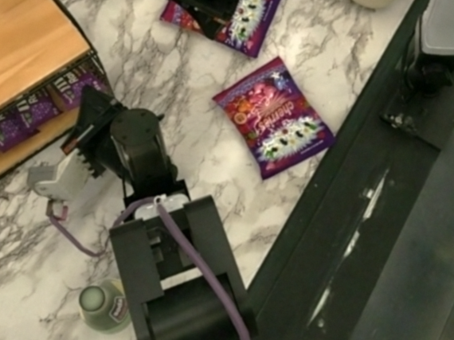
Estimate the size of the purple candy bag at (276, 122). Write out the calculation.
True size ≈ 16.6 cm
Edges: (246, 75), (301, 162)
Apparent size = √((301 - 246)² + (162 - 75)²) = 103 px
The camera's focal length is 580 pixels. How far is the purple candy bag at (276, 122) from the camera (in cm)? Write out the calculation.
Depth = focal length · true size / apparent size = 580 · 16.6 / 103 = 93.5 cm
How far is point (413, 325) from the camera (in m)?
0.850
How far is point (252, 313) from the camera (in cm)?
46.0
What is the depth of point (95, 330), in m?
0.714
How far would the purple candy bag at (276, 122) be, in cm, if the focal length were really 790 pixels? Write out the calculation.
Depth = focal length · true size / apparent size = 790 · 16.6 / 103 = 127.3 cm
